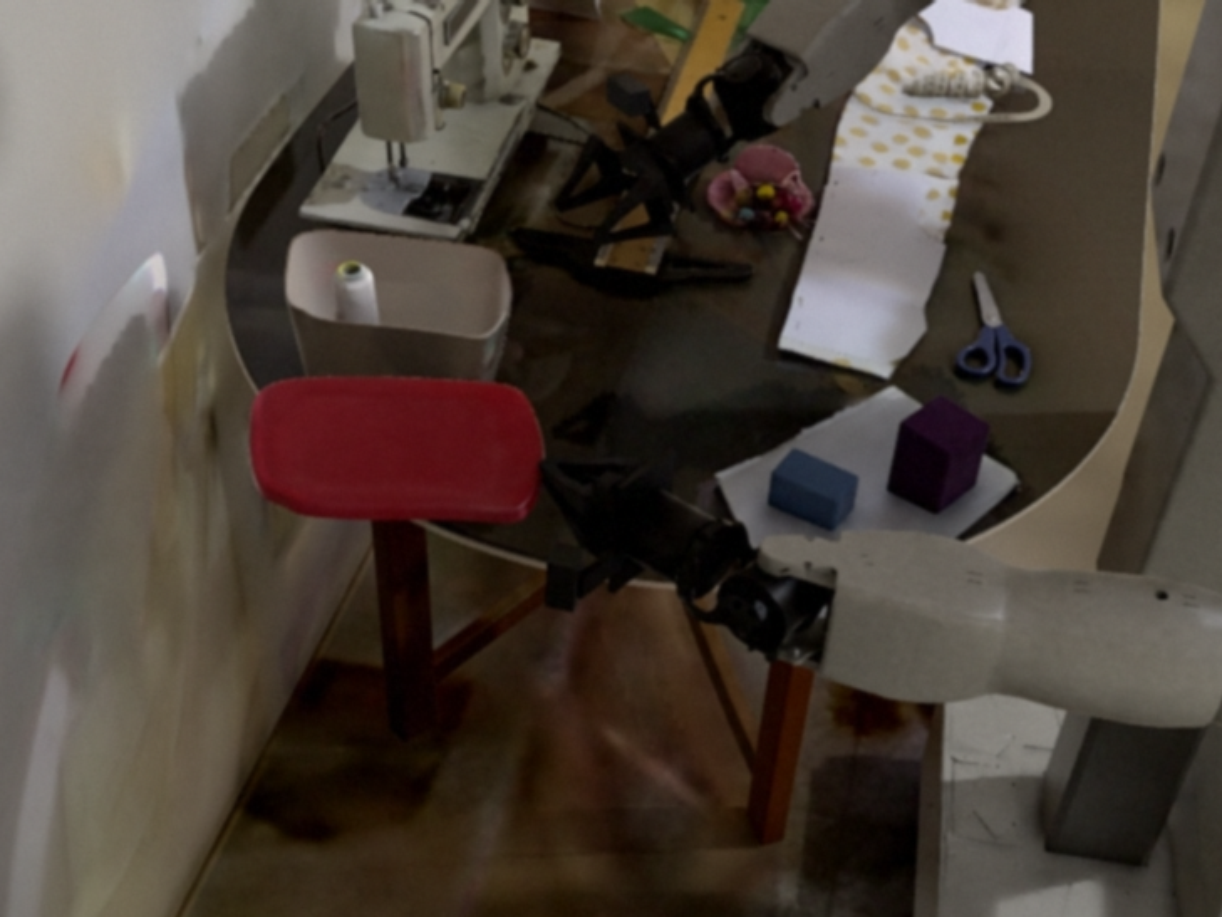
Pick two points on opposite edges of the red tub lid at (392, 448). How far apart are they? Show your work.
True size ≈ 22.8 cm
Edges: (248, 445), (544, 452)
Apparent size = √((544 - 248)² + (452 - 445)²) = 296 px
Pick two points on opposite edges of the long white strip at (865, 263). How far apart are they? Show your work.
True size ≈ 14.3 cm
Edges: (808, 246), (933, 283)
Apparent size = √((933 - 808)² + (283 - 246)²) = 130 px
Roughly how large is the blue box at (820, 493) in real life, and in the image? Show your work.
True size ≈ 8.4 cm
Edges: (771, 471), (853, 508)
Apparent size = √((853 - 771)² + (508 - 471)²) = 90 px
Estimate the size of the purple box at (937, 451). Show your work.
True size ≈ 10.2 cm
Edges: (923, 509), (951, 400)
Apparent size = √((951 - 923)² + (509 - 400)²) = 113 px
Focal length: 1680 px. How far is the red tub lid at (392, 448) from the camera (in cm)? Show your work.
Depth = focal length · true size / apparent size = 1680 · 22.8 / 296 = 129.4 cm
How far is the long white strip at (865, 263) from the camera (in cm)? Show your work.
Depth = focal length · true size / apparent size = 1680 · 14.3 / 130 = 184.8 cm
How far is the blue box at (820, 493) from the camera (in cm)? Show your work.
Depth = focal length · true size / apparent size = 1680 · 8.4 / 90 = 156.8 cm
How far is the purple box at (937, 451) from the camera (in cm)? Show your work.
Depth = focal length · true size / apparent size = 1680 · 10.2 / 113 = 151.6 cm
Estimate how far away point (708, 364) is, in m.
1.72
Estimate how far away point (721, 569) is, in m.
1.26
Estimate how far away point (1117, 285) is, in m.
1.86
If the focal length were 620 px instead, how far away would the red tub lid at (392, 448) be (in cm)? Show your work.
Depth = focal length · true size / apparent size = 620 · 22.8 / 296 = 47.8 cm
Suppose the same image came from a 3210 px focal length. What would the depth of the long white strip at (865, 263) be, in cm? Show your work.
Depth = focal length · true size / apparent size = 3210 · 14.3 / 130 = 353.1 cm
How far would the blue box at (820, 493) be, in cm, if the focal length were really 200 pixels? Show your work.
Depth = focal length · true size / apparent size = 200 · 8.4 / 90 = 18.7 cm
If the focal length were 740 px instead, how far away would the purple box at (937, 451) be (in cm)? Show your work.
Depth = focal length · true size / apparent size = 740 · 10.2 / 113 = 66.8 cm
